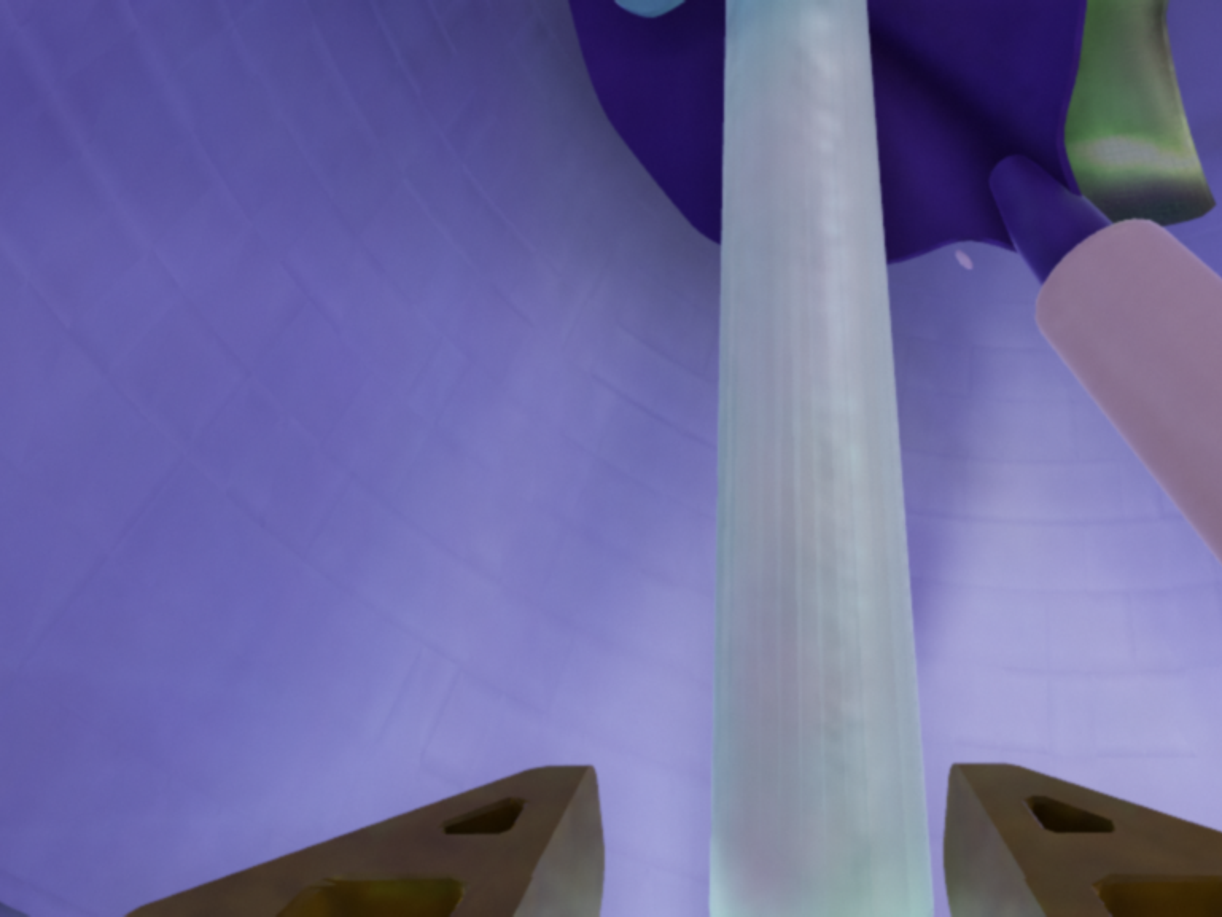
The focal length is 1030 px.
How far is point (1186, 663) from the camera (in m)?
0.140
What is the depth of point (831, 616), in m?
0.101
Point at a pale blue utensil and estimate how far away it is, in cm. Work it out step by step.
Position in the image: (829, 771)
Endpoints: (717, 458), (900, 458)
Size in pixels = 900 - 717 = 183 px
True size: about 1.9 cm
Depth = focal length * true size / size in pixels = 1030 * 1.9 / 183 = 10.7 cm
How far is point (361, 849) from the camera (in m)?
0.074
